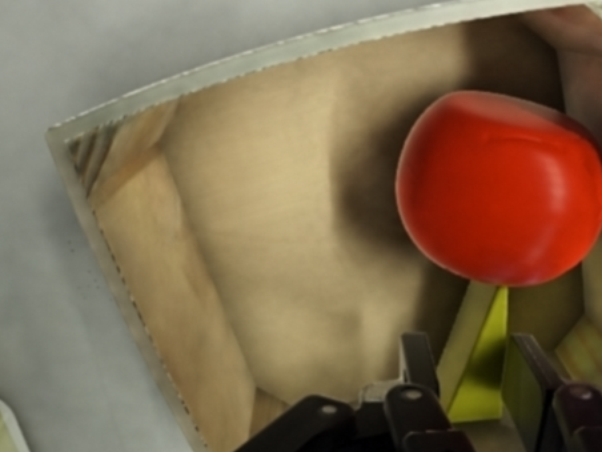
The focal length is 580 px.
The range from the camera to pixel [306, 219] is 0.182 m.
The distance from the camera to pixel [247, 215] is 0.182 m.
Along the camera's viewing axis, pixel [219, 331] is 0.182 m out.
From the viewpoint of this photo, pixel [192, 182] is 0.179 m away.
